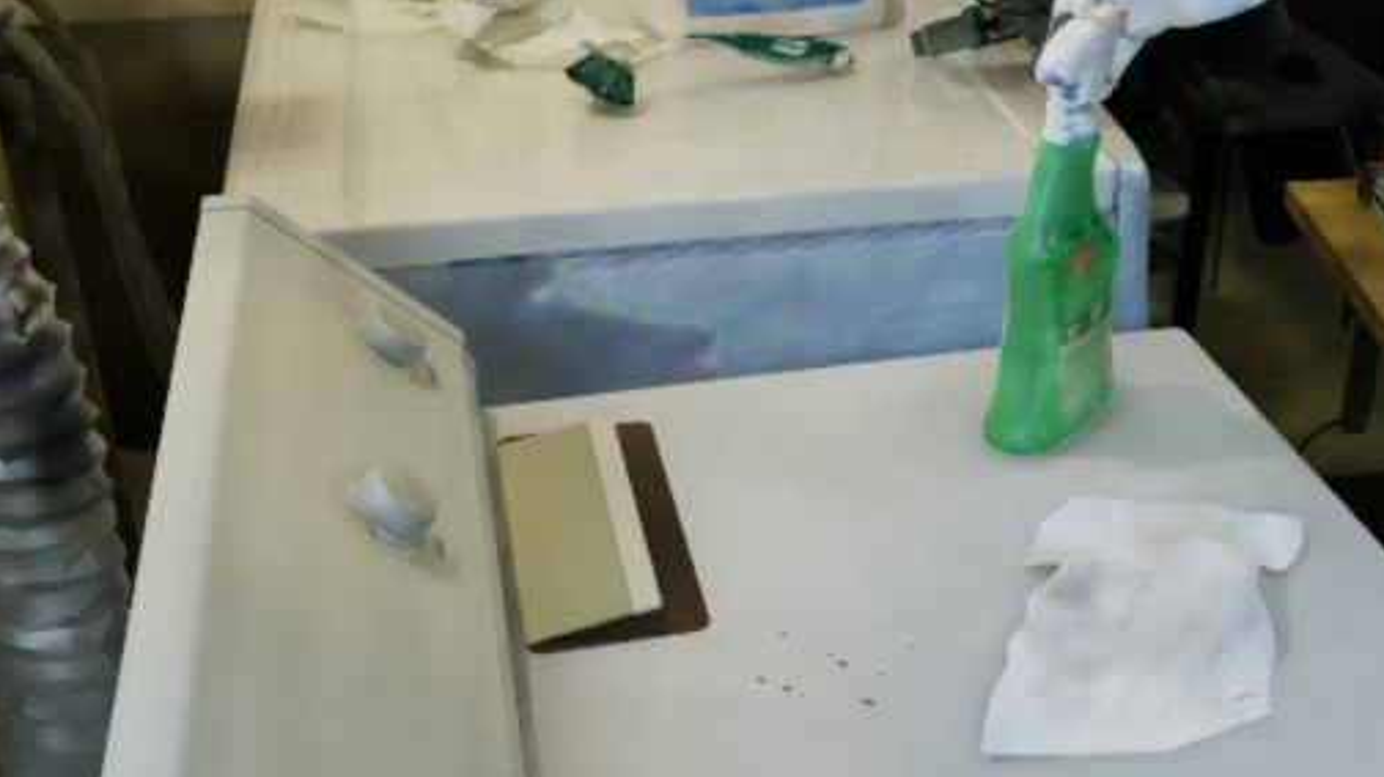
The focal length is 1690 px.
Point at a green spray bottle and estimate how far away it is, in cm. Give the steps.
Location: (1053, 322)
Edge pixels: (1044, 449), (1082, 146)
Size in pixels = √((1082 - 1044)² + (449 - 146)²) = 305 px
True size ≈ 19.3 cm
Depth = focal length × true size / size in pixels = 1690 × 19.3 / 305 = 106.9 cm
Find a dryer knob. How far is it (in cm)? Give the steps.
Location: (399, 336)
Edge pixels: (365, 315), (420, 356)
Size in pixels = √((420 - 365)² + (356 - 315)²) = 69 px
True size ≈ 3.8 cm
Depth = focal length × true size / size in pixels = 1690 × 3.8 / 69 = 93.1 cm
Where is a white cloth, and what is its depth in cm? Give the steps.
Location: (1138, 654)
Edge pixels: (1026, 617), (1274, 655)
Size in pixels = √((1274 - 1026)² + (655 - 617)²) = 251 px
True size ≈ 13.2 cm
Depth = focal length × true size / size in pixels = 1690 × 13.2 / 251 = 88.9 cm
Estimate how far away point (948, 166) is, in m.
1.249
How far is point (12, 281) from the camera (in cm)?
92.9
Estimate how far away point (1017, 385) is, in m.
1.050
